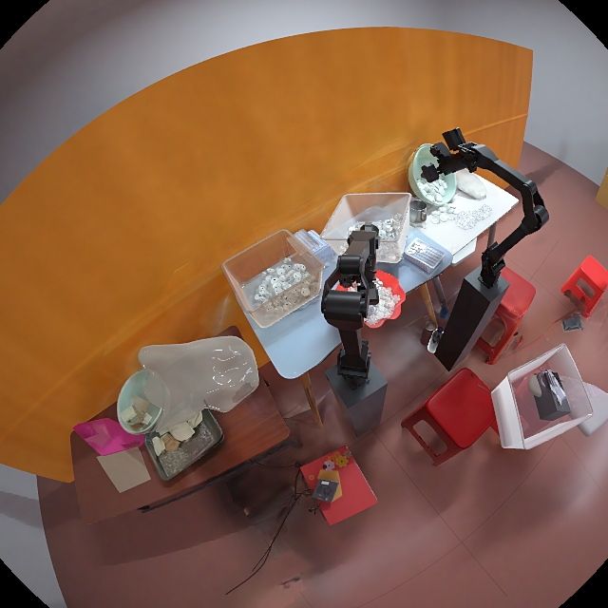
What depth would a depth sensor at the camera report for the large translucent plastic bag at column 171, row 385 (centimeters)? Answer in a sentence.
Answer: The estimated depth of the large translucent plastic bag at column 171, row 385 from the camera is 95.7 cm.
Which has the lower depth value, the spot at column 345, row 285 or the clear plastic bin at column 269, row 270? Answer in a sentence.
Answer: From the camera's viewpoint, the closer of the spot at column 345, row 285 and the clear plastic bin at column 269, row 270 is the spot at column 345, row 285.
need distance the clear plastic bin at column 269, row 270 to the large translucent plastic bag at column 171, row 385
Use centimeters. Answer in a sentence.
Answer: The vector from the clear plastic bin at column 269, row 270 to the large translucent plastic bag at column 171, row 385 has a length of 61.0 cm.
